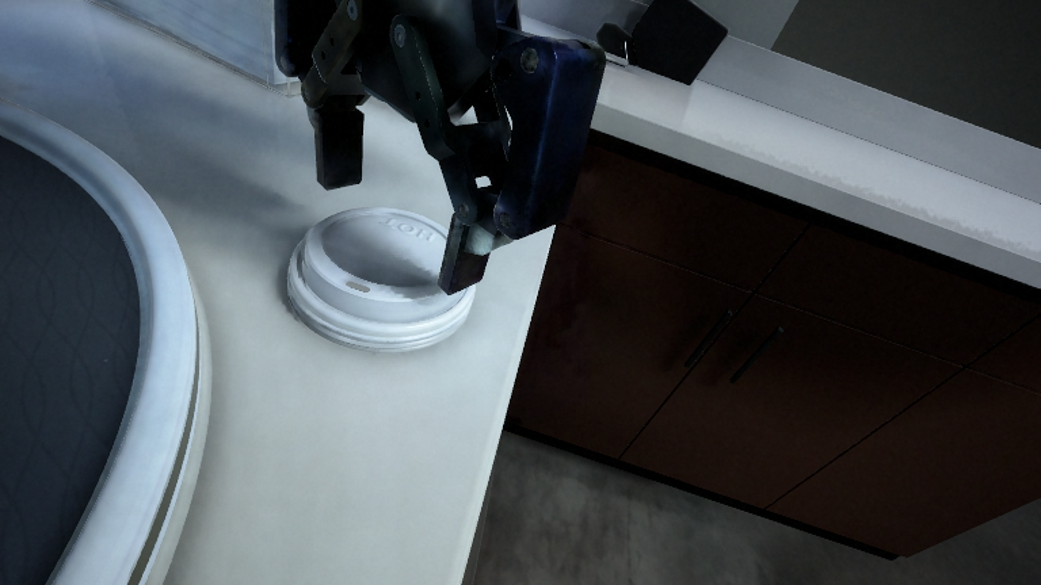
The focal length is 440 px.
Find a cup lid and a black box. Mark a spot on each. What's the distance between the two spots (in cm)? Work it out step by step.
Cup lid: pixel (376, 256), depth ≈ 21.2 cm
Black box: pixel (670, 26), depth ≈ 92.0 cm
Difference in the image plane ≈ 65.9 cm
Depth difference = 92.0 - 21.2 = 70.8 cm
Straight-line distance = √(difference in the image plane² + depth difference²) = √(65.9² + 70.8²) = 96.7 cm
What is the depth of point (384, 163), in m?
0.334
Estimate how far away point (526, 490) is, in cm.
108.7
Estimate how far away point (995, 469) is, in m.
0.951
